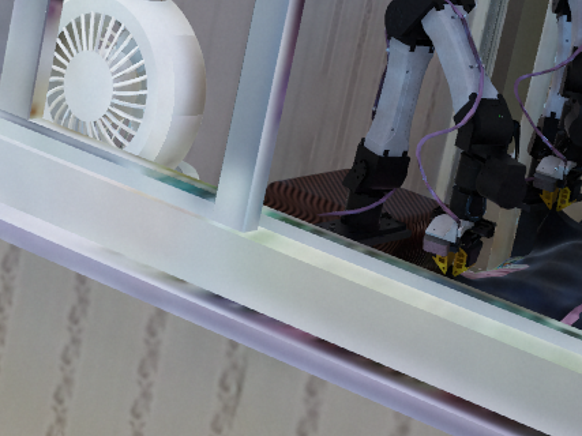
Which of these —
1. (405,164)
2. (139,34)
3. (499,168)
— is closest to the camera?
(139,34)

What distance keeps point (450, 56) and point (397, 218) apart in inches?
21.40

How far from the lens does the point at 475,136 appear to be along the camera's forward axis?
12.489 feet

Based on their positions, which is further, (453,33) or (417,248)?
(417,248)

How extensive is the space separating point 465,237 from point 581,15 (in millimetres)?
754

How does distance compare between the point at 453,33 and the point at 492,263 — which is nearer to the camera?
the point at 453,33

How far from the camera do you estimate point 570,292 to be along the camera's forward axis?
3981mm

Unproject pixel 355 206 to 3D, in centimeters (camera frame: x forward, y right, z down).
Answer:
(407.4, 10.7, -1.9)

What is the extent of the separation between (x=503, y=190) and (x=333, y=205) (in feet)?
2.094

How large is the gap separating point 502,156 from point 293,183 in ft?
2.317

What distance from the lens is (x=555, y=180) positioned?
4.344 metres

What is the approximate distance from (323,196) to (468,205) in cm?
59.6

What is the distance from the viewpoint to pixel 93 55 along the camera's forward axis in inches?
111.15

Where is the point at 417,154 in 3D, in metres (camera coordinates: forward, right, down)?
(3.766, 0.196, -0.098)

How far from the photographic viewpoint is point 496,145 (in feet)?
12.616

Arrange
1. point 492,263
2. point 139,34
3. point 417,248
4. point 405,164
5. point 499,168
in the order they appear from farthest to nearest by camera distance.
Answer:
point 492,263 > point 417,248 > point 405,164 > point 499,168 > point 139,34

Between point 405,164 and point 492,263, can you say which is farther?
point 492,263

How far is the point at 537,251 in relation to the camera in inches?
171.31

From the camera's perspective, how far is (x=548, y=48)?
559.3cm

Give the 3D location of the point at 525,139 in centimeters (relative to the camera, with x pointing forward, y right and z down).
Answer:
(565.4, 54.3, -18.1)

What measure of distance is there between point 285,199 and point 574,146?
0.528 m

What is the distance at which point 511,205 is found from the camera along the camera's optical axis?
3791 millimetres

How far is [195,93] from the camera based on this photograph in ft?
9.171
